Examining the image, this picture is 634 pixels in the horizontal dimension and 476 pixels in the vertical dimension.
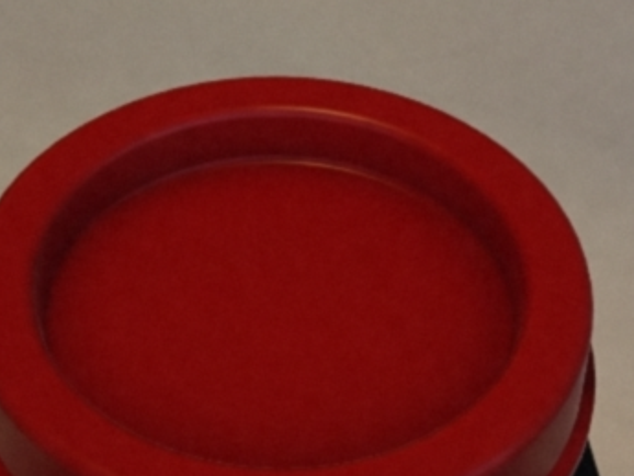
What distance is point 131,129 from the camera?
14.5cm

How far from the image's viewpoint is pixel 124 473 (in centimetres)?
12.3

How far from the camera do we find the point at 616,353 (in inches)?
12.03

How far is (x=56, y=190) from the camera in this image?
14.1 cm

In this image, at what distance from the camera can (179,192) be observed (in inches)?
5.80

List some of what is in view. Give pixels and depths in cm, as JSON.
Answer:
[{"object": "clay tub", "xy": [260, 285], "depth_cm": 14.1}]

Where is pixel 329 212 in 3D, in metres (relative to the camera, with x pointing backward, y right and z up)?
(-0.146, 0.001, 0.002)

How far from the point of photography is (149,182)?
0.15 metres

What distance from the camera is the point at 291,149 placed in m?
0.15

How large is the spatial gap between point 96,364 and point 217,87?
0.082 ft

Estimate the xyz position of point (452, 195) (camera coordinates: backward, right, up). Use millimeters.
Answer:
(-145, 10, 3)

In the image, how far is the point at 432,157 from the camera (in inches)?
5.71
